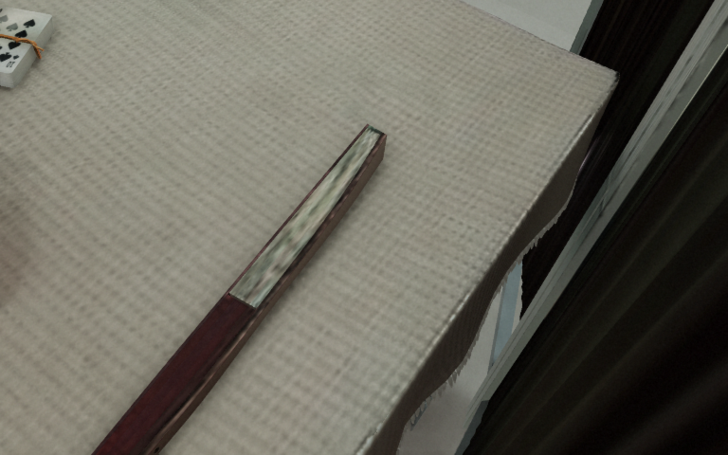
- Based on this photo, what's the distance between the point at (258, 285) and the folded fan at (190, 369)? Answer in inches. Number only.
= 2.9
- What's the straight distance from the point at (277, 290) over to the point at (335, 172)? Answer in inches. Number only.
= 4.5
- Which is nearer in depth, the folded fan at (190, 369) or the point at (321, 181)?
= folded fan at (190, 369)
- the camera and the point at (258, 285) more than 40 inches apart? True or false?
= False
